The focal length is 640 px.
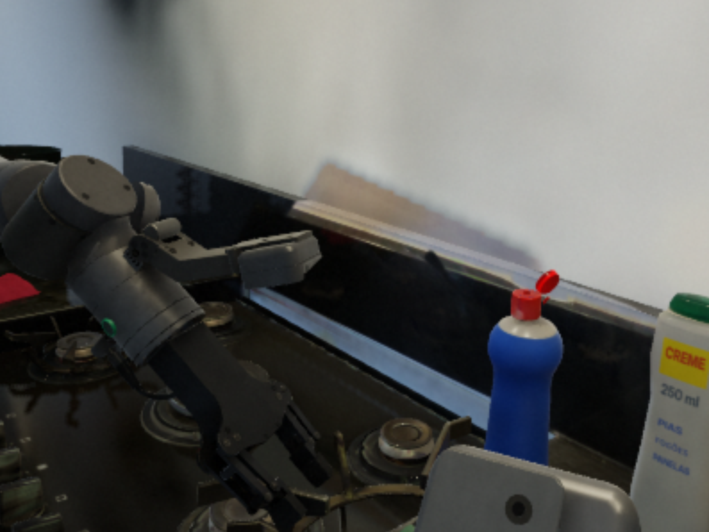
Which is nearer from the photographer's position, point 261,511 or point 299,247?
point 299,247

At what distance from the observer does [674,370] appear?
21.62 inches

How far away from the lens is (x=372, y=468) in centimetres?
79.1

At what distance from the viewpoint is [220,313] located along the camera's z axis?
118.7 cm

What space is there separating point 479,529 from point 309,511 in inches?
14.69

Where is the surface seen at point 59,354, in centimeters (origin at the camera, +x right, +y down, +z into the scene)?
(-44.2, 12.9, 104.5)

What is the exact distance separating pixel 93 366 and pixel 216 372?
0.631 metres

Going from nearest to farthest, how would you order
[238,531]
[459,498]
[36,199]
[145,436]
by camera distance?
[459,498]
[36,199]
[238,531]
[145,436]

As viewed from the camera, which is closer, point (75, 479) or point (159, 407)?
point (75, 479)

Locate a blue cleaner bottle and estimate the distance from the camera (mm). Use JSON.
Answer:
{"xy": [518, 397], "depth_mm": 567}

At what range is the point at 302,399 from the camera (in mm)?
971

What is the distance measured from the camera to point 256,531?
20.44 inches

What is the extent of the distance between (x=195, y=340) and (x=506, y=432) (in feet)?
0.936

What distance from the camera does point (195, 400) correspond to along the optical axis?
0.465m

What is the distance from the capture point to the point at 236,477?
45.5 cm

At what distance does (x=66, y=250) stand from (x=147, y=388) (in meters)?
0.570

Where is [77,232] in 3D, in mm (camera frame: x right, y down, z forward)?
(-187, -24, 461)

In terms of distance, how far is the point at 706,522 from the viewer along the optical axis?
56.3 cm

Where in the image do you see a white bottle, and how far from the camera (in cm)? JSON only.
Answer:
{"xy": [708, 365], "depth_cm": 52.6}
